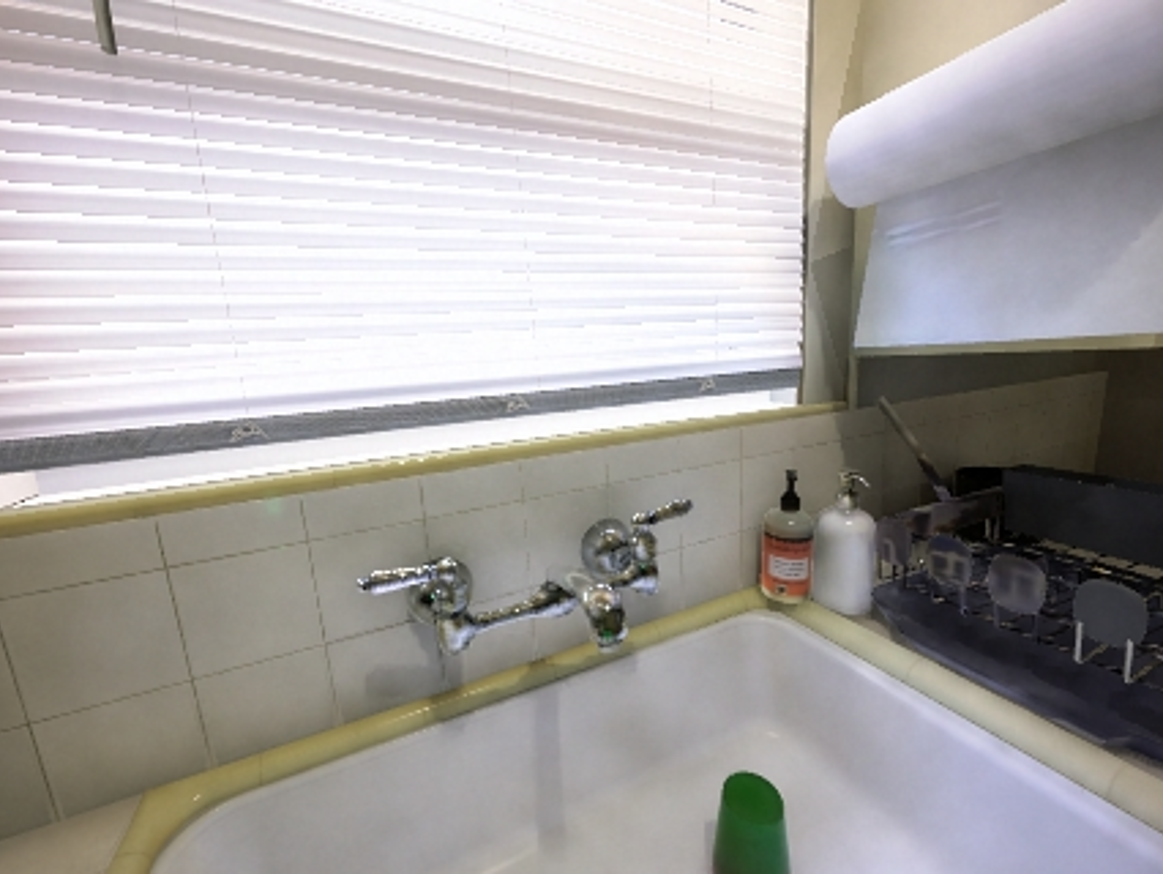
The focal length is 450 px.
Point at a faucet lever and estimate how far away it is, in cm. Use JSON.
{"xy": [375, 588], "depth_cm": 38.2}
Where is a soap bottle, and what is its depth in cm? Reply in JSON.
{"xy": [784, 547], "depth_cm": 62.5}
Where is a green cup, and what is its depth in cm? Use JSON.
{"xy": [746, 815], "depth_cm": 43.2}
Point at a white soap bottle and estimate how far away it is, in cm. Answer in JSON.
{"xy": [847, 583], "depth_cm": 60.4}
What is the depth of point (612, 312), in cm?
54.9
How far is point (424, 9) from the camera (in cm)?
43.5
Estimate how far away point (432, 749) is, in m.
0.486
